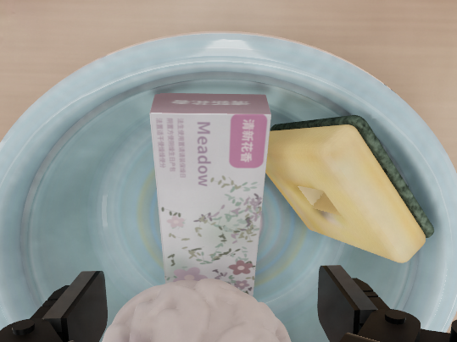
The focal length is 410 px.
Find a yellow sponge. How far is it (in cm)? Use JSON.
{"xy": [307, 154], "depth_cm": 16.9}
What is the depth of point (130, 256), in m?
0.276
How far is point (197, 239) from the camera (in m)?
0.215
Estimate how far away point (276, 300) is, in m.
0.286
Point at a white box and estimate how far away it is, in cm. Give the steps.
Position in the image: (205, 182)
Edges: (156, 185), (262, 195)
Span in pixels = √((262 - 156)² + (195 - 185)²) = 106 px
Actual span ≈ 5.1 cm
Distance = focal length × actual span / span in pixels = 410 × 5.1 / 106 = 19.7 cm
